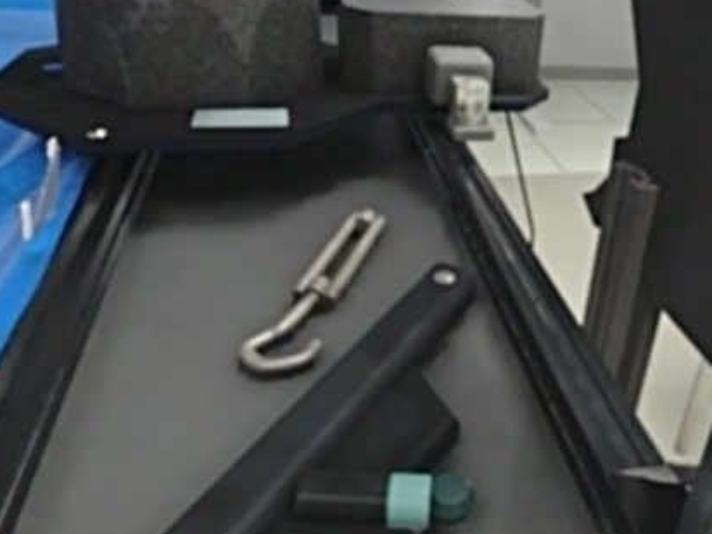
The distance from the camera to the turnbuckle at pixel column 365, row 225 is 321 millimeters.
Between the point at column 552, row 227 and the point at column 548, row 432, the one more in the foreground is the point at column 548, row 432.
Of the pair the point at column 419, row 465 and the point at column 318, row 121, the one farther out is the point at column 318, row 121.
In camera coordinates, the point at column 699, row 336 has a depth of 167 millimeters.
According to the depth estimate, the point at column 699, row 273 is 165 millimeters from the camera.
